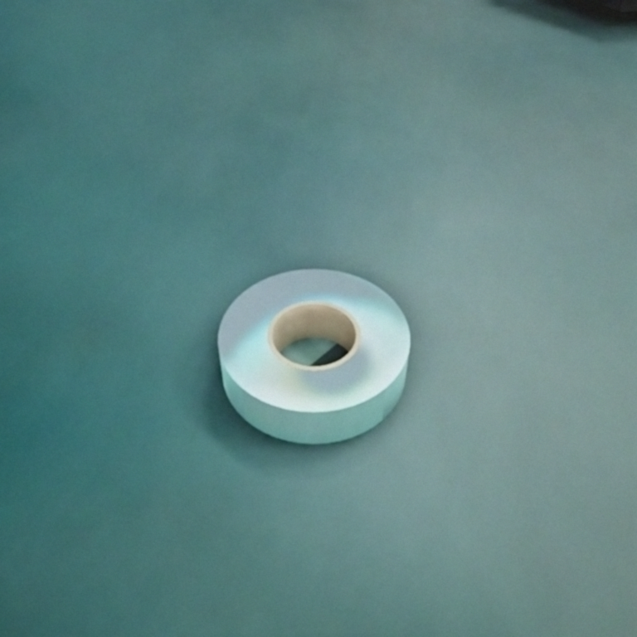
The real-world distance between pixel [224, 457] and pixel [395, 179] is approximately 13 cm.
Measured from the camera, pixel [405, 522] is 18 cm away.
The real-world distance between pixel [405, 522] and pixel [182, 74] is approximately 23 cm.
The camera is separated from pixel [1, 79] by 33 cm.
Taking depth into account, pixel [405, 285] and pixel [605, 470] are 8 cm apart.
